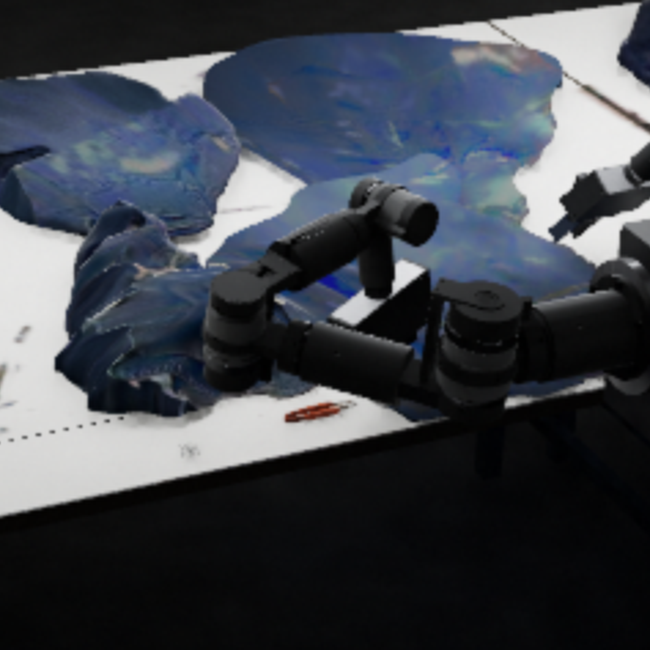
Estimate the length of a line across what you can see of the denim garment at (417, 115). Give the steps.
True size ≈ 59.9 cm
Endpoints: (203, 78), (552, 139)
Size in the image = sqrt((552 - 203)^2 + (139 - 78)^2) = 354 px
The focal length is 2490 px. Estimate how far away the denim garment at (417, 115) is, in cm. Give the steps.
Depth = focal length * true size / size in the image = 2490 * 59.9 / 354 = 421.3 cm
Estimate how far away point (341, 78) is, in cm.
419.9
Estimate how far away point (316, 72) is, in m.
4.214
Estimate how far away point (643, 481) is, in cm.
486.5
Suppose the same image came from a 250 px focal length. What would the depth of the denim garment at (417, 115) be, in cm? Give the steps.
Depth = focal length * true size / size in the image = 250 * 59.9 / 354 = 42.3 cm
